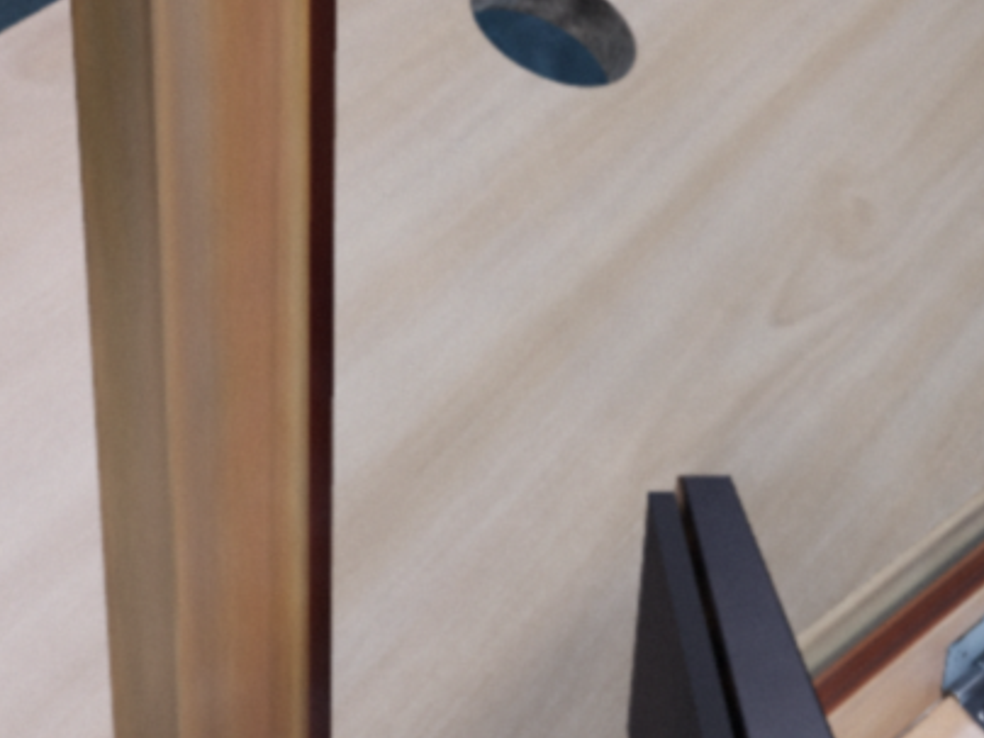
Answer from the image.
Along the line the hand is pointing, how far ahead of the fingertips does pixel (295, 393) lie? 32 millimeters in the pointing direction.
